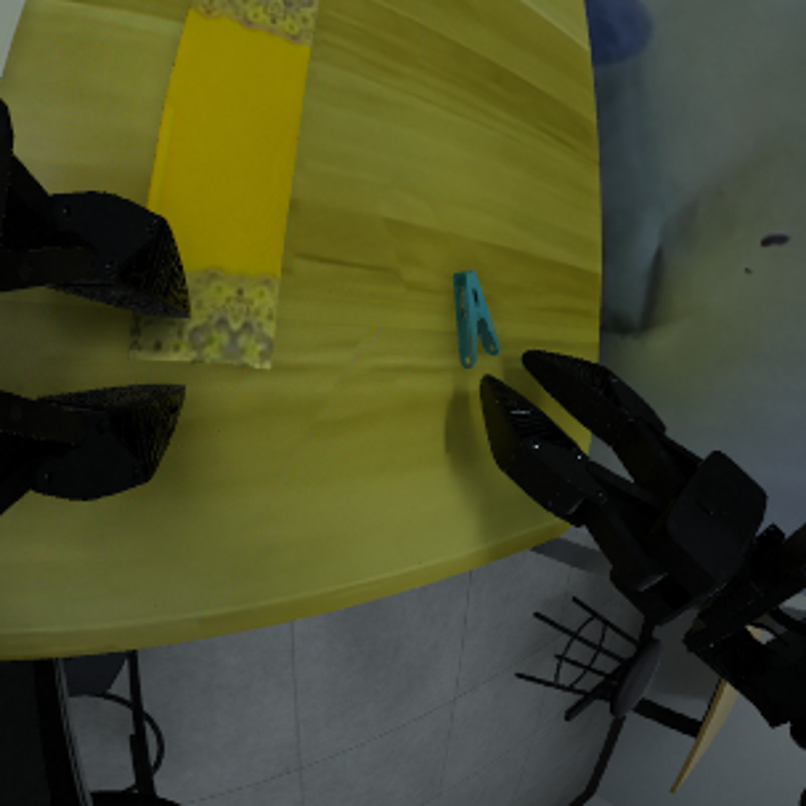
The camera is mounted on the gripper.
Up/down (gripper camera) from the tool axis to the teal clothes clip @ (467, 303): Up.
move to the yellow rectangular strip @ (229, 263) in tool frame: 1.0 centimetres right, 4.0 centimetres up, 3.0 centimetres forward.
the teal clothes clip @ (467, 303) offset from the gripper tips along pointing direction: 11.3 centimetres.
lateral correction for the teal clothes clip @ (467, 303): Right.
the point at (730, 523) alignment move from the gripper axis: 25.1 centimetres right, 8.5 centimetres down.
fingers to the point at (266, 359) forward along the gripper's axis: 4.6 centimetres.
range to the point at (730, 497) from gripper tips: 27.2 centimetres.
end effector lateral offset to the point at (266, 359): 2.4 centimetres right.
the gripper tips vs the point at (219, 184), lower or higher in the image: Lower.
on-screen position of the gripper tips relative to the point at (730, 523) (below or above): Above.
